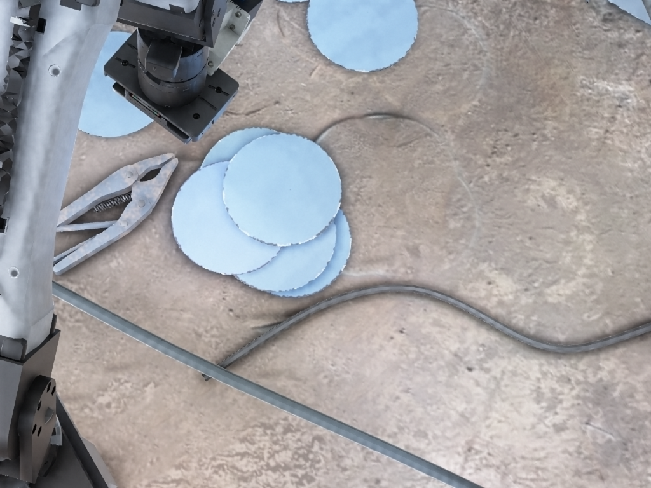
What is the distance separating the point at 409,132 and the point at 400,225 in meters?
0.100

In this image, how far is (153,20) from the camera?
2.612 ft

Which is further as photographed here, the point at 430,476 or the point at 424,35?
the point at 424,35

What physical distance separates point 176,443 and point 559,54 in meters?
0.559

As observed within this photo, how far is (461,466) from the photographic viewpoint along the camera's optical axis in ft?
3.470

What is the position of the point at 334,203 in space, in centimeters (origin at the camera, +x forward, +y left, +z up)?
(111.0, -0.8, 4.0)

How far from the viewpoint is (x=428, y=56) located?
117.2 cm

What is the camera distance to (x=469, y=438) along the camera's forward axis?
1065 millimetres

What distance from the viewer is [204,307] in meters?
1.088

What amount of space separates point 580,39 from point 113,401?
1.993 ft

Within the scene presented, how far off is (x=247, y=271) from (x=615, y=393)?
14.72 inches

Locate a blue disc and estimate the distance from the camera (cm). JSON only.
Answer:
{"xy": [200, 223], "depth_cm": 110.0}

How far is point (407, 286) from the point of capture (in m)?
1.095

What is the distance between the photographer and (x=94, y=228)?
3.597ft

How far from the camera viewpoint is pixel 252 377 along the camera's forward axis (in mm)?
1072

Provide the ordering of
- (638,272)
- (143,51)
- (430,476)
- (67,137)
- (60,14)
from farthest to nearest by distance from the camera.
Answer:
1. (638,272)
2. (430,476)
3. (143,51)
4. (67,137)
5. (60,14)

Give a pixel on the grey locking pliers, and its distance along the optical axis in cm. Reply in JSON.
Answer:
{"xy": [114, 184], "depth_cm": 110.2}

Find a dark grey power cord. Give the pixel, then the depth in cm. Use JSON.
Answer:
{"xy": [485, 319], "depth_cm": 109.0}

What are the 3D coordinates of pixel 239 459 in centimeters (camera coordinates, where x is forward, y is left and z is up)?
(105.0, 8.0, -20.2)

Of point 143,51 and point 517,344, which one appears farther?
point 517,344
